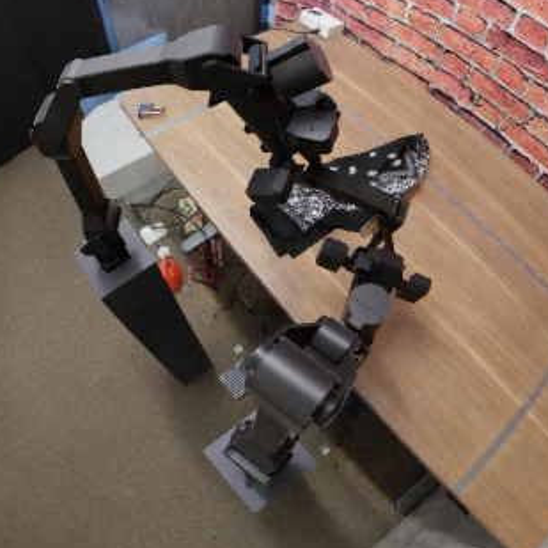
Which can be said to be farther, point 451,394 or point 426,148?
point 426,148

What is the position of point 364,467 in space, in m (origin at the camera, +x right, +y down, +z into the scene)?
(0.321, 0.725, 1.444)

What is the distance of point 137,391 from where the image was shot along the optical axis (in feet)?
5.180

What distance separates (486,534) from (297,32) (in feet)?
4.987

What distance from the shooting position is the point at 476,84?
93.6 centimetres

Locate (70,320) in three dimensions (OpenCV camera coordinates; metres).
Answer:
(-0.892, 0.210, 1.706)

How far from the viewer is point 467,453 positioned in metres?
0.670

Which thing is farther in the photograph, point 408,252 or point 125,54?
point 408,252

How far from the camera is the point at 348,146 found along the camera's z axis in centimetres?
98.9

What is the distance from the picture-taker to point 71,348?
64.97 inches

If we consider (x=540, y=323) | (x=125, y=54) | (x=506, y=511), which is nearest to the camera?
(x=125, y=54)

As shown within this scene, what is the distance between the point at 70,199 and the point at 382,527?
2043 millimetres

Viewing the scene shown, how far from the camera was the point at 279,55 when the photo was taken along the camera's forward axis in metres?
0.430

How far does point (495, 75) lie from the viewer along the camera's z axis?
0.868m

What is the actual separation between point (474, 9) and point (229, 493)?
66.53 inches

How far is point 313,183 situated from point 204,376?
1.177 metres

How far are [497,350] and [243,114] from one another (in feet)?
2.140

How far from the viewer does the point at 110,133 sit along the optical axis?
193.7 cm

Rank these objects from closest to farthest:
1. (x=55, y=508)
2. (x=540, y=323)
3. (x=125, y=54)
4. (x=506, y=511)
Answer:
(x=125, y=54), (x=506, y=511), (x=540, y=323), (x=55, y=508)

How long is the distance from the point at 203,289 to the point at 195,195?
0.892 meters

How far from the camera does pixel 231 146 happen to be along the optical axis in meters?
0.989

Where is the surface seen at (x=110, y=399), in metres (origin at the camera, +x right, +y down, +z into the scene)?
(-0.653, 0.503, 1.560)

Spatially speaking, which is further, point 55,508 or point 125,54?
point 55,508
